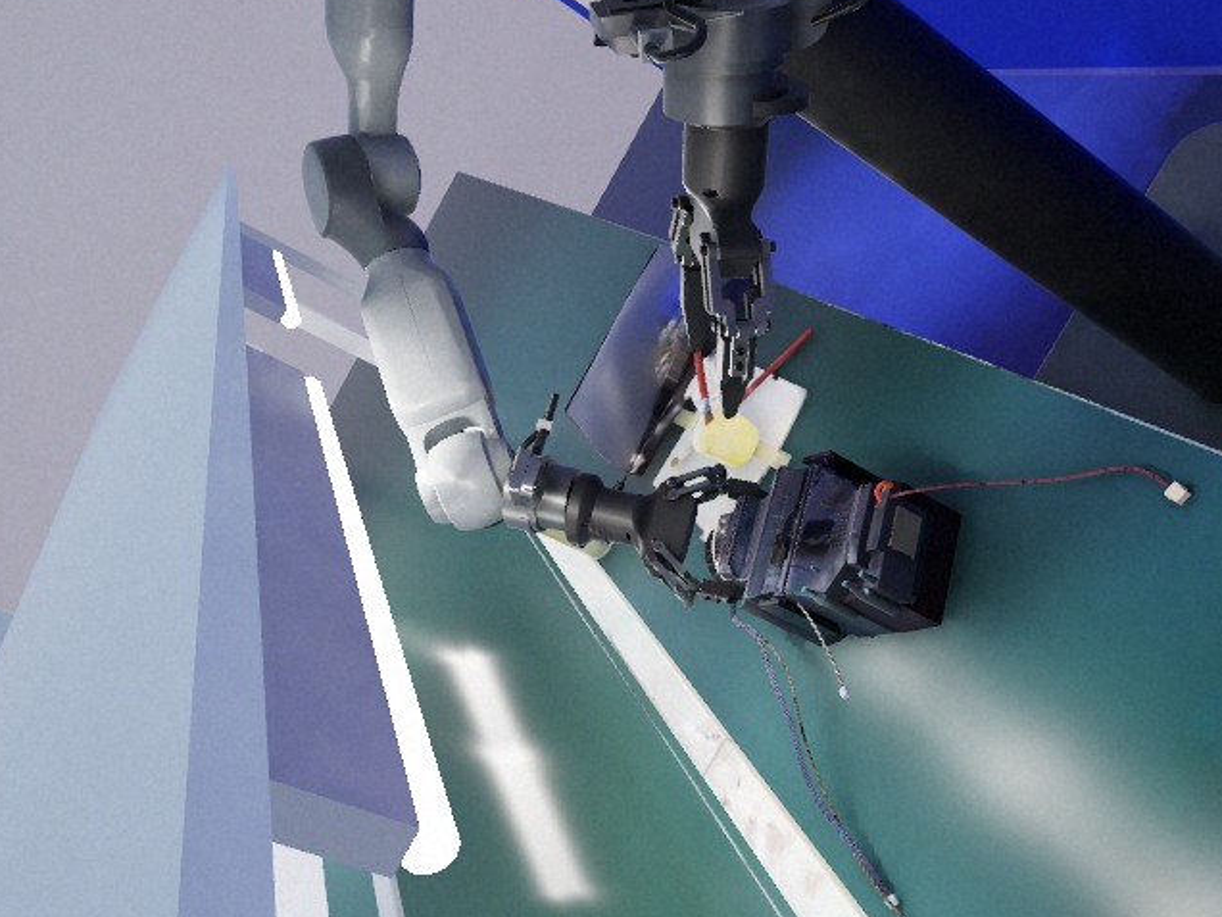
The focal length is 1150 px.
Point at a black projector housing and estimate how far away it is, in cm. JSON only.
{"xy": [844, 516], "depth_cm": 91.8}
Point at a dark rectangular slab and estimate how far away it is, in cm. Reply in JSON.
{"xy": [625, 395], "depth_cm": 152.8}
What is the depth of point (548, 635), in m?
1.499
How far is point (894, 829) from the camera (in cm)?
85.5
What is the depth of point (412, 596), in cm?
203.4
